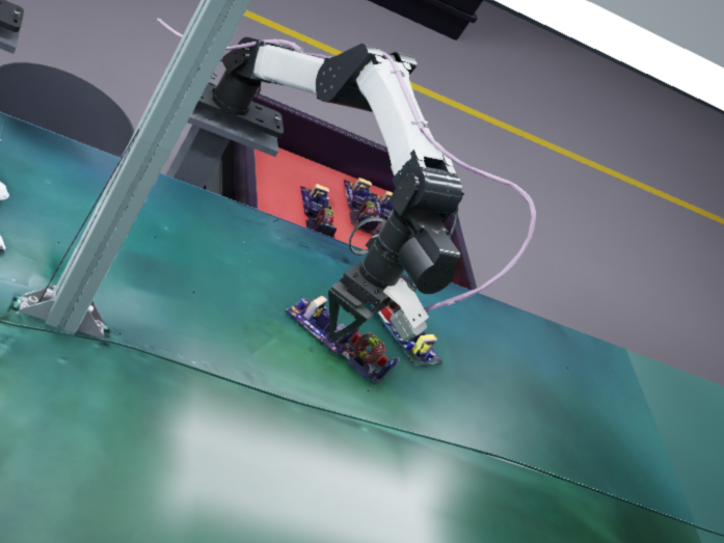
The depth of the metal post located at (98, 239) is 158 cm.
The depth of the surface at (263, 70) is 210 cm.
The depth of the surface at (373, 358) is 190 cm.
The depth of the surface at (509, 344) is 218 cm.
The depth of the circuit board located at (375, 361) is 191 cm.
The depth of the surface at (553, 368) is 220 cm.
From the surface at (304, 190) to the circuit board located at (375, 361) it is 85 cm.
